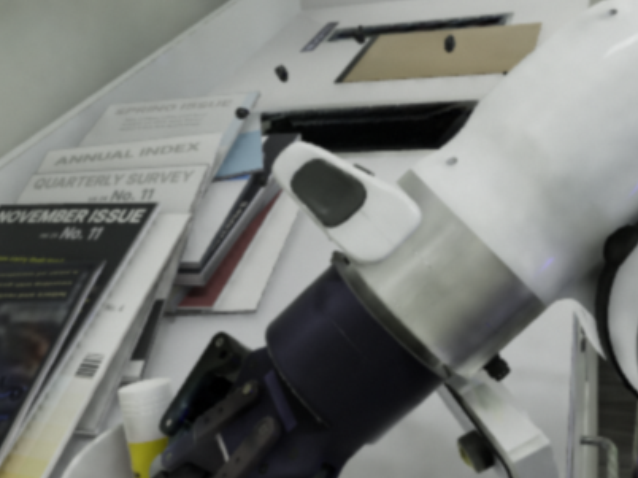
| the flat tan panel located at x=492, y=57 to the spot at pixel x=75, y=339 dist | 0.790 metres |
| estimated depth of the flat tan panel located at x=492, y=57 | 1.159 metres |
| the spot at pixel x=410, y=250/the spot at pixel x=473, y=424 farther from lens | the spot at pixel x=473, y=424 |
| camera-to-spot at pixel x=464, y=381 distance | 0.373 metres |
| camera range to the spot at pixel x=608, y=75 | 0.307 metres |
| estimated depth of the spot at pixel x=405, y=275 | 0.320 metres |
